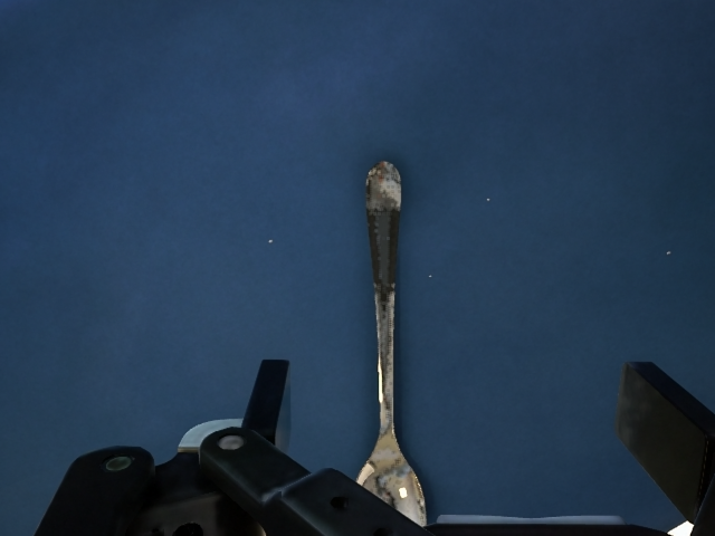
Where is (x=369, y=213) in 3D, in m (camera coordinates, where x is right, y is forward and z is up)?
(0.004, 0.225, 0.020)

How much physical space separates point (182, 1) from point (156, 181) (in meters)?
0.063

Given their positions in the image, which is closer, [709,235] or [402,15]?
[402,15]

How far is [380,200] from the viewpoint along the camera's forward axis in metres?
0.223

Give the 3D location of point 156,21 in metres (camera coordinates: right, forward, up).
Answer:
(-0.069, 0.205, 0.084)

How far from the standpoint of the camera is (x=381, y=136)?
0.721 ft

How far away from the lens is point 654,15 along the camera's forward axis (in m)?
0.212

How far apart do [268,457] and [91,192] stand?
0.510ft

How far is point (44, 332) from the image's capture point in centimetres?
23.5

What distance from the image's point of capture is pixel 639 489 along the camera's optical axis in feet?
0.882

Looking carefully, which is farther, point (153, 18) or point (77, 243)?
point (77, 243)

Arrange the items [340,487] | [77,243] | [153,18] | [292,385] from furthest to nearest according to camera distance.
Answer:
[292,385] → [77,243] → [153,18] → [340,487]

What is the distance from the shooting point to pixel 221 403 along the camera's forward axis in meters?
0.247

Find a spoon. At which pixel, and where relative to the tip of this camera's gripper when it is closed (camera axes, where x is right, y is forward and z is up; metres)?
(407,496), offset (-0.004, 0.091, -0.069)

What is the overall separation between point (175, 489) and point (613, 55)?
0.202 metres

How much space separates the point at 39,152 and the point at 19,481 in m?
0.140

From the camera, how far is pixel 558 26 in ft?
0.695

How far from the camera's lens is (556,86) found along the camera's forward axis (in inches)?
8.57
